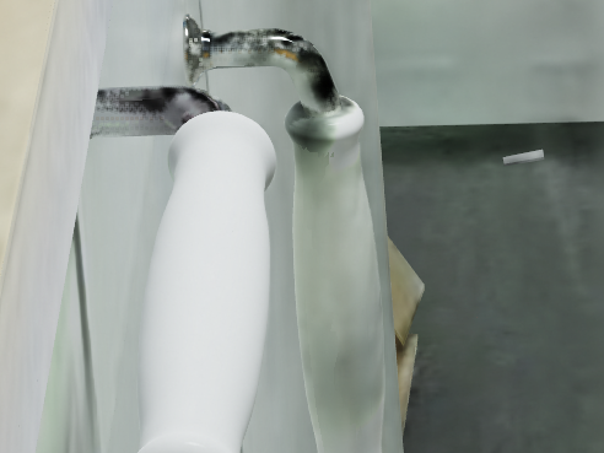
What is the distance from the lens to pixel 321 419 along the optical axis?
0.980 m

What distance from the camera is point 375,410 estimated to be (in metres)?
0.980

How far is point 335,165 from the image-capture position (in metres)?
0.947

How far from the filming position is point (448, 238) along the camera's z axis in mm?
2287

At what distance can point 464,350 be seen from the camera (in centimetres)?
219.0

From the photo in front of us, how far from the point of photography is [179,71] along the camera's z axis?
0.926 metres

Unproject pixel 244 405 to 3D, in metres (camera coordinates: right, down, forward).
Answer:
(-0.008, 0.025, 0.633)

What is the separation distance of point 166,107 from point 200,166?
0.101 feet

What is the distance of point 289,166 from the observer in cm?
121.5

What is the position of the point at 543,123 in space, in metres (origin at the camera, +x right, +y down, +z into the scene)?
(0.128, -0.055, 2.387)

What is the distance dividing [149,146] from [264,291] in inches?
7.38

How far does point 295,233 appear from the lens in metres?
0.960

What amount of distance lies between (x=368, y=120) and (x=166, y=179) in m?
0.718

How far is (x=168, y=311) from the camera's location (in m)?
0.645

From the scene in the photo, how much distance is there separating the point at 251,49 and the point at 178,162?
0.246m

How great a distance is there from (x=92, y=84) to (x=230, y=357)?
0.200 ft

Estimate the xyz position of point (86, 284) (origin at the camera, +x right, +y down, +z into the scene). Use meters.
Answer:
(-0.035, 0.009, 0.737)
